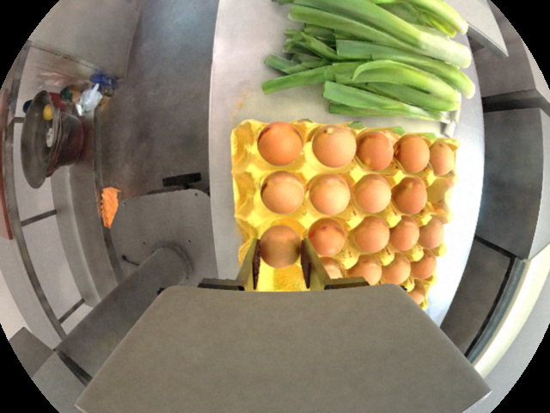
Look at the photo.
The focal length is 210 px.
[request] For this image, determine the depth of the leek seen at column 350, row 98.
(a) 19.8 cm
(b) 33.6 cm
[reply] a
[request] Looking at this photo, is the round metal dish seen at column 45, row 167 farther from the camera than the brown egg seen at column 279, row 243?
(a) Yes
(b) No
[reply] a
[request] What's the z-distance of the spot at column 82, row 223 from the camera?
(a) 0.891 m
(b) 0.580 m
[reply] a
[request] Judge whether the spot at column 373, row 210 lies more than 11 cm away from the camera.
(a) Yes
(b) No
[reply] a
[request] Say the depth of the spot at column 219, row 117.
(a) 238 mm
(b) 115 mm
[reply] a
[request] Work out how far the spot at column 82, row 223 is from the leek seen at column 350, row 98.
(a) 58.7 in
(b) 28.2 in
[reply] a
